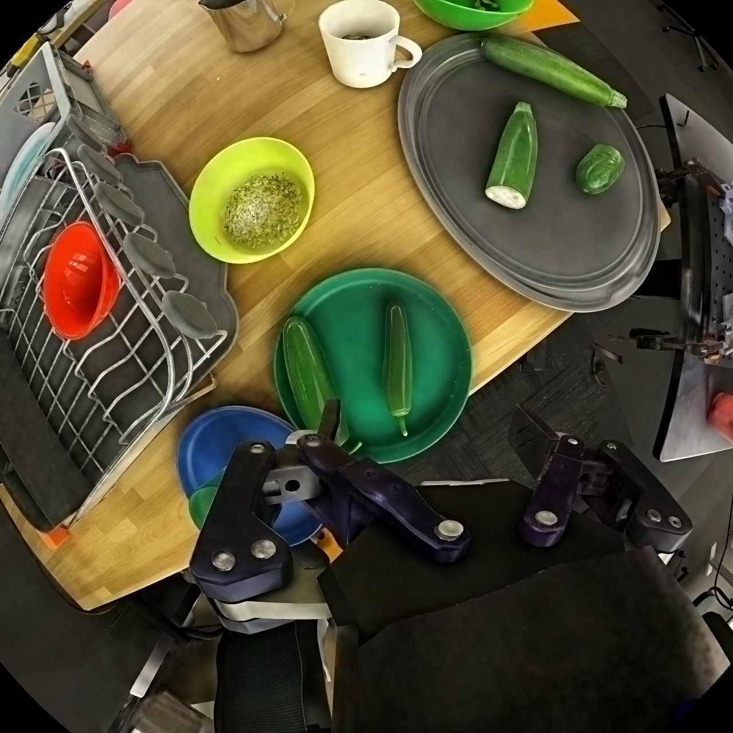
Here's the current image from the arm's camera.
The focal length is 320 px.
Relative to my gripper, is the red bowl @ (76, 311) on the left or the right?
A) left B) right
A)
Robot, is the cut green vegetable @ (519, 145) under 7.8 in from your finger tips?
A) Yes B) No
B)
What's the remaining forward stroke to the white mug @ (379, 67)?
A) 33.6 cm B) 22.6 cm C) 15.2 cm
C)
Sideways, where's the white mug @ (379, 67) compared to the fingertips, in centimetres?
1.9 cm left
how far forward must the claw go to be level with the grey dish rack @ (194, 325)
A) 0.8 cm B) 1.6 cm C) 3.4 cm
C)
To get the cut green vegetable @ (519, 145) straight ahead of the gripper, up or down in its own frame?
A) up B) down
A)
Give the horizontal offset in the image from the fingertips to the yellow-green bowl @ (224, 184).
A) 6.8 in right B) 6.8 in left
B)
